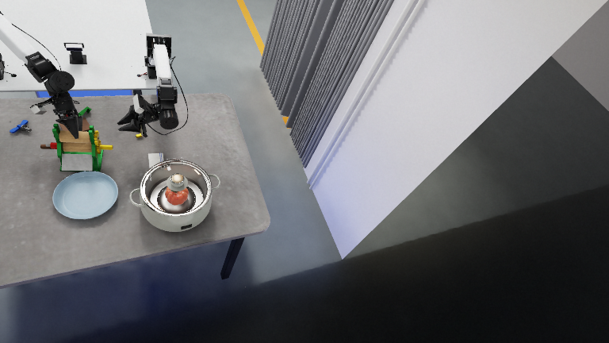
### Is it the surface at (97, 54) or the clear lid located at (187, 182) that's farther from the camera?
the surface at (97, 54)

### For the blue plate located at (96, 190) and the surface at (369, 261), which is farther from the camera?
the surface at (369, 261)

### Give me the range from the camera to the surface at (326, 253). Don't use digits.
two hundred twenty-six centimetres

### Give me the range from the camera to the surface at (305, 28). Don't use digits.
two hundred twenty-eight centimetres

### Distance of the roller located at (84, 137) from the lens? Don't use digits.
one hundred twenty-one centimetres

### How far away does the surface at (340, 118) sit from the point where this was shot? Don't use digits.
two hundred eight centimetres

